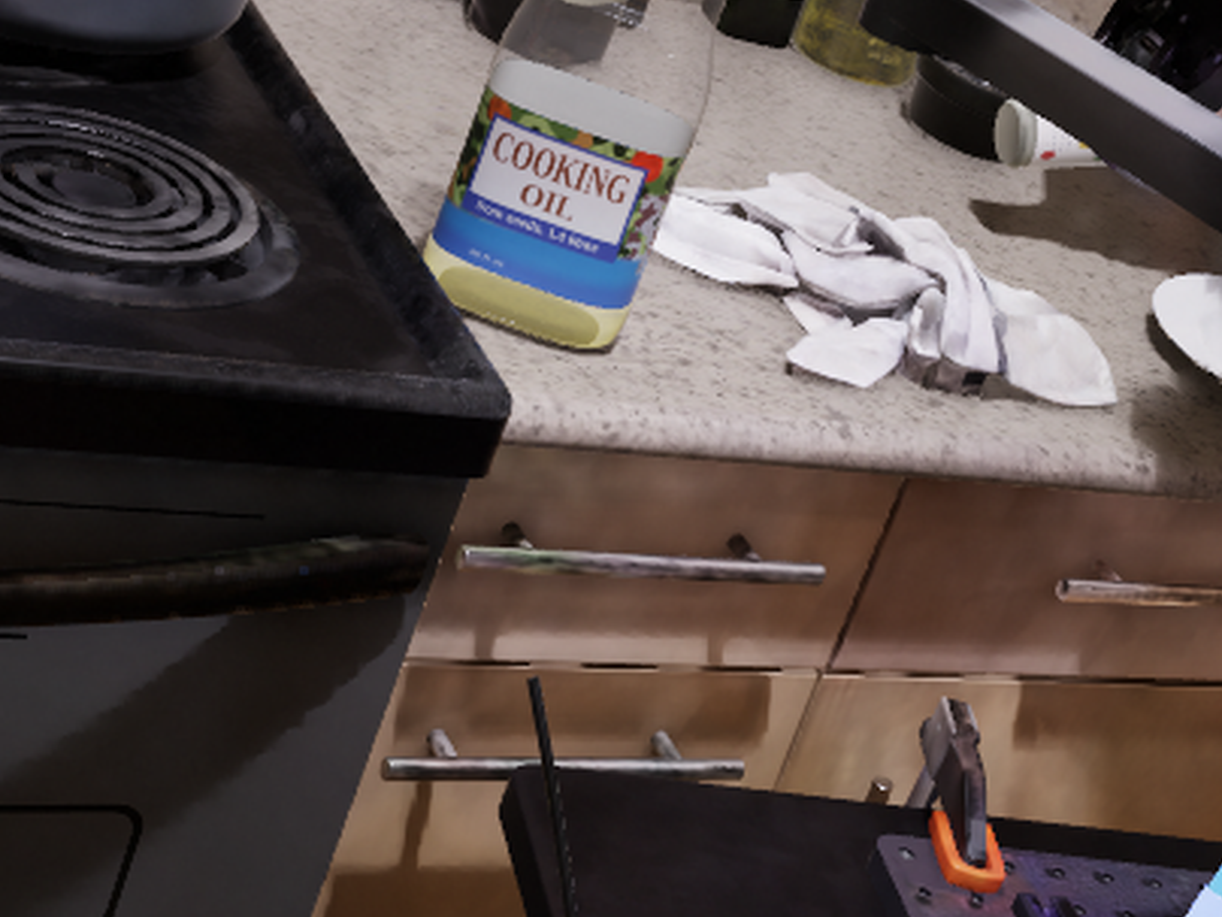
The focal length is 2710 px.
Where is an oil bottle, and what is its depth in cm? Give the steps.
Pixel: (633, 68)
Edge pixels: (496, 51), (698, 125)
Span in pixels = √((698 − 496)² + (125 − 51)²) = 215 px
Physical span ≈ 10.1 cm
Distance = focal length × physical span / span in pixels = 2710 × 10.1 / 215 = 127.3 cm
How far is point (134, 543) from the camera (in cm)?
108.7
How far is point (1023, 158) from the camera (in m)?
1.67
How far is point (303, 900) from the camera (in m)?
1.21
